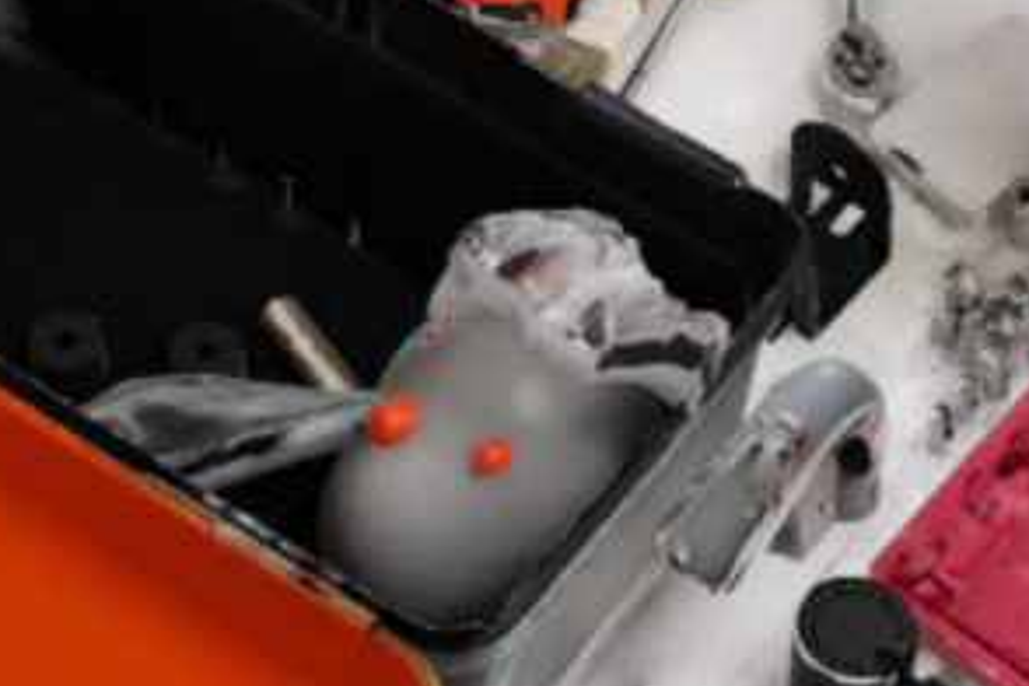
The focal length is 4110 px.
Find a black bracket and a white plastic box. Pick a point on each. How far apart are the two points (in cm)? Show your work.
Black bracket: at (831, 281), depth ≈ 159.8 cm
White plastic box: at (964, 110), depth ≈ 163.1 cm
Difference in the image plane ≈ 8.4 cm
Depth difference = 163.1 - 159.8 = 3.3 cm
Distance = √(difference in the image plane² + depth difference²) = √(8.4² + 3.3²) = 9.0 cm
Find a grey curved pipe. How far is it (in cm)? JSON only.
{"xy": [841, 481], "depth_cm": 150.5}
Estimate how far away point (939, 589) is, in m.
1.50
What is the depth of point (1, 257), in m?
1.59
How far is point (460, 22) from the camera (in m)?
1.49
